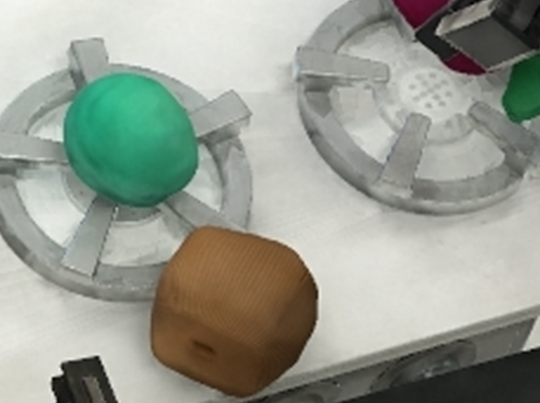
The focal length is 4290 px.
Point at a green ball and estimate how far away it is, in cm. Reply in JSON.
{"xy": [159, 147], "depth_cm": 203.9}
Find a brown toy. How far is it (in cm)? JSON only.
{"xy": [239, 340], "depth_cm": 200.1}
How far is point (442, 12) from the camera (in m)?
2.050
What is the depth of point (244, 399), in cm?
205.8
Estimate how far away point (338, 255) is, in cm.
210.4
